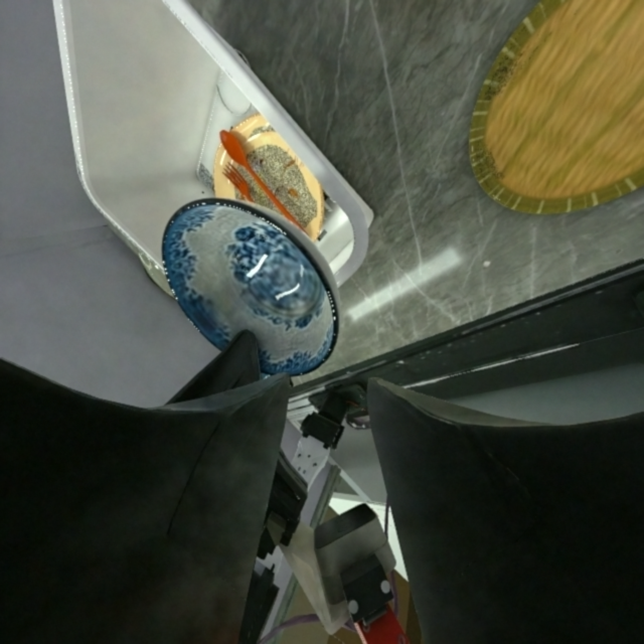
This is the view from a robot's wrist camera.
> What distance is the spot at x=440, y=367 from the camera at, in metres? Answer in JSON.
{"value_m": 0.425}
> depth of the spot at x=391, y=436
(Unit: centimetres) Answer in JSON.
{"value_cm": 7.7}
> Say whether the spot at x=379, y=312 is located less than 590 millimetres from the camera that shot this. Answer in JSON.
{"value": true}
